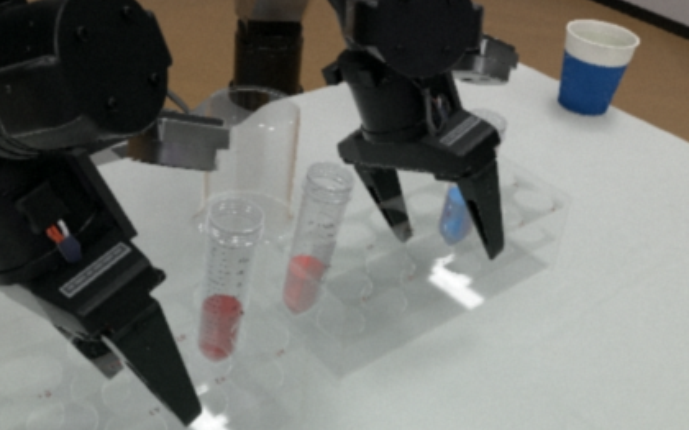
I need to know: is the test tube at pixel (228, 224) over 70 cm from the camera? (Y/N)
Answer: N
Length of the straight line joining the test tube at pixel (228, 224) and pixel (133, 91), in centimeters? Round it.
Answer: ~15 cm
Report the depth value at pixel (596, 173). I need it in centimeters. Round it.
Answer: That's 84 cm.
Need depth of pixel (133, 91) from the camera. I need it in centimeters. Round it.
Answer: Its depth is about 33 cm.
How much distance separates the camera from pixel (168, 201), in centimeters? Round it.
Answer: Its depth is about 71 cm.
I'm checking: pixel (59, 118) further than 60 cm from the camera? (Y/N)
Answer: N
How far into the scene is pixel (7, 240), counting from the camera, in centimeters? Round it.
Answer: Depth: 38 cm.
For this image, determine the depth of pixel (15, 322). I need it in centimeters. Round it.
Answer: About 57 cm.
